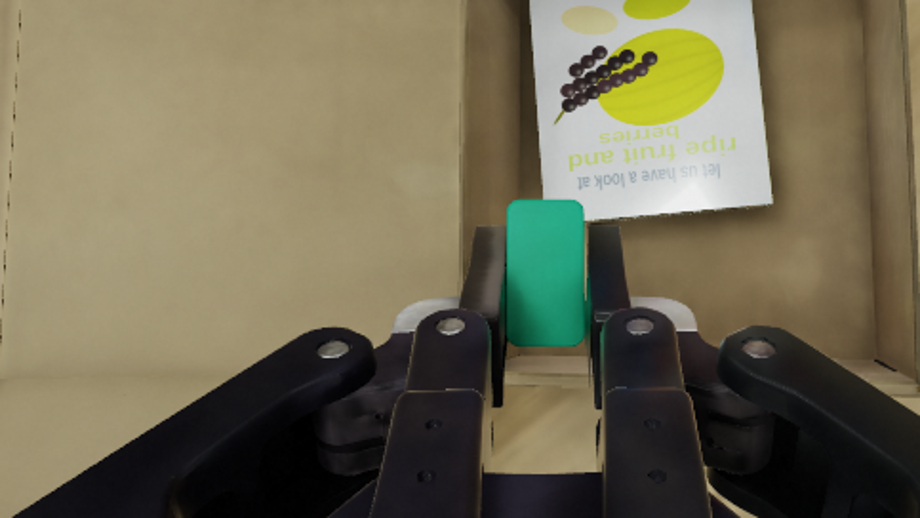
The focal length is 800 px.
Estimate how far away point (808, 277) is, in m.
0.314
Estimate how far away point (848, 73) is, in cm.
31.7
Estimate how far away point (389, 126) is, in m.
0.278
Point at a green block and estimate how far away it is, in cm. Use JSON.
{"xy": [559, 296], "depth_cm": 15.5}
